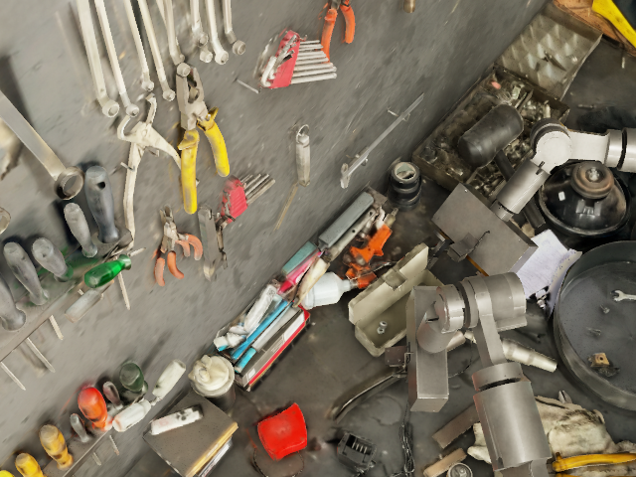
Prompt: Depth estimate for the yellow handled pliers at (x=189, y=189), please.
A) 54 centimetres
B) 105 centimetres
Response: B) 105 centimetres

Prompt: i need the depth for the cardboard box at (x=197, y=443)
A) 134 centimetres
B) 245 centimetres
Response: A) 134 centimetres

Prompt: Check whether the distance from the camera to pixel (x=212, y=252) exceeds 300 centimetres.
A) No
B) Yes
Response: A) No

Prompt: Determine whether pixel (x=447, y=49) is located at a distance greater than 80 centimetres from the camera.
A) Yes
B) No
Response: A) Yes

